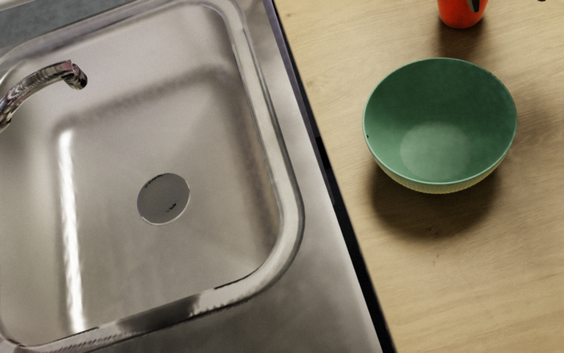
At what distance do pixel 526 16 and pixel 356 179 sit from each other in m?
0.288

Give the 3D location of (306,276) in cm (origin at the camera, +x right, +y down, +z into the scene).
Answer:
(2.6, 10.5, 58.4)

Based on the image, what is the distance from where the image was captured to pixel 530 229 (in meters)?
0.548

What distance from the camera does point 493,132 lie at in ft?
1.890

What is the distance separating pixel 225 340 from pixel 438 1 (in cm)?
45.2

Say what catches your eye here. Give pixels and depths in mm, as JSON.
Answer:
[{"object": "green bowl", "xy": [450, 124], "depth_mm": 612}, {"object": "curved faucet spout", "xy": [50, 73], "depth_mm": 625}]

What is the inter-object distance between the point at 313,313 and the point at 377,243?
9.7cm

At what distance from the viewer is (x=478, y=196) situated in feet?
1.886

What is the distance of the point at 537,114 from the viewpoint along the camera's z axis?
601 mm

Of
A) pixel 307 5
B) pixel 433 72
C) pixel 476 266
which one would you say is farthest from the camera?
pixel 307 5

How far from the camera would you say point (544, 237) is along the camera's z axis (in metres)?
0.542

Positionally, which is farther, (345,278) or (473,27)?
(473,27)

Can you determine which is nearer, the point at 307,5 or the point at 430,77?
the point at 430,77

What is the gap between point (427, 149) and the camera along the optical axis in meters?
0.607

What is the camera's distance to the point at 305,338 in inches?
21.89

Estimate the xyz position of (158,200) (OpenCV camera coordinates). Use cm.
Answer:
(-18.7, 3.6, 84.6)

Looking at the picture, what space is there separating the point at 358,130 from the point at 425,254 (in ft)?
0.539

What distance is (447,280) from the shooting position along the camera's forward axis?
1.781ft
